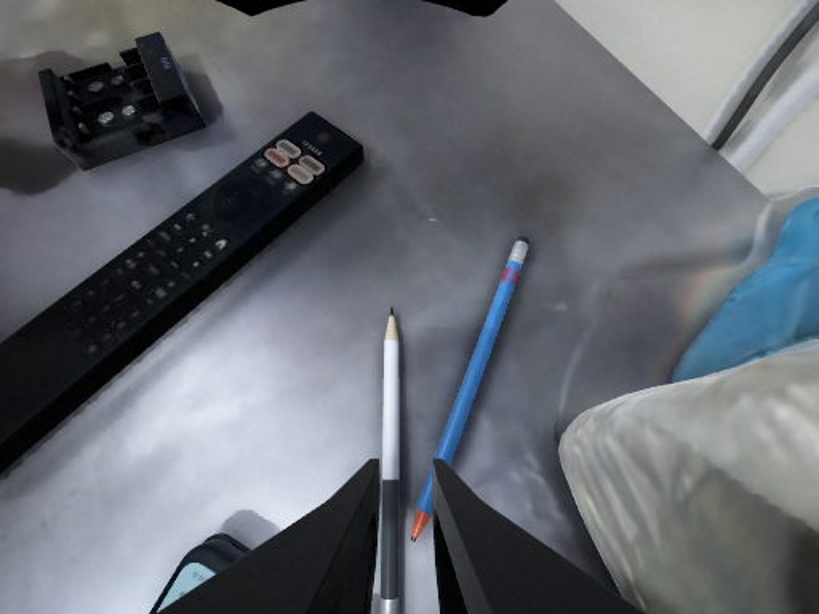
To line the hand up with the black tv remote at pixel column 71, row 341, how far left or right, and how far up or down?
15.2 cm left / 2.0 cm up
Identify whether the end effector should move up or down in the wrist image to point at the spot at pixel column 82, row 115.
Up
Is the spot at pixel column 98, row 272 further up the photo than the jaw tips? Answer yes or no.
Yes
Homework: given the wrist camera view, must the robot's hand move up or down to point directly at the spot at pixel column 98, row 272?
Up
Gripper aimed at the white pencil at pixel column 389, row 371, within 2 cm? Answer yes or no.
Yes
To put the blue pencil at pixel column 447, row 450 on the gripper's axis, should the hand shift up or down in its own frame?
Down
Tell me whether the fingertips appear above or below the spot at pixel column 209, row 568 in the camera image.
Above
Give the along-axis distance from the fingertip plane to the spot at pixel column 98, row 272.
~8.6 cm
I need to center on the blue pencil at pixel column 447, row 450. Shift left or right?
Right
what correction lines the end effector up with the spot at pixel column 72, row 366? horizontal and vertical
14.7 cm left / 1.1 cm up
